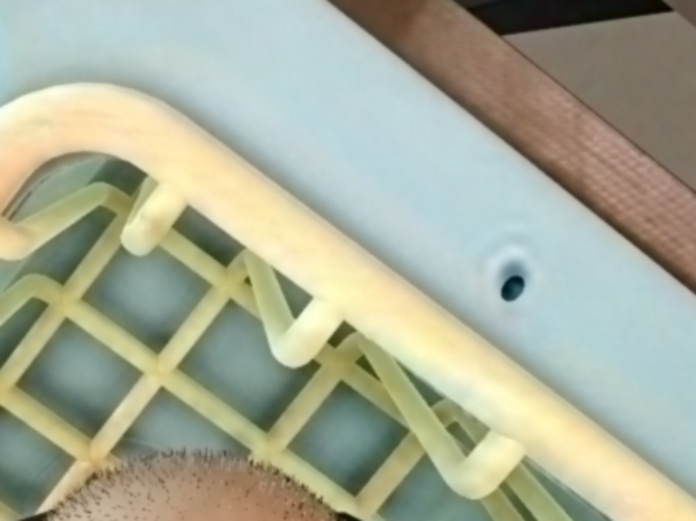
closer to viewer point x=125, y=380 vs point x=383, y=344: point x=383, y=344
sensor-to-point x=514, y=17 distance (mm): 464
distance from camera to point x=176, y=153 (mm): 71
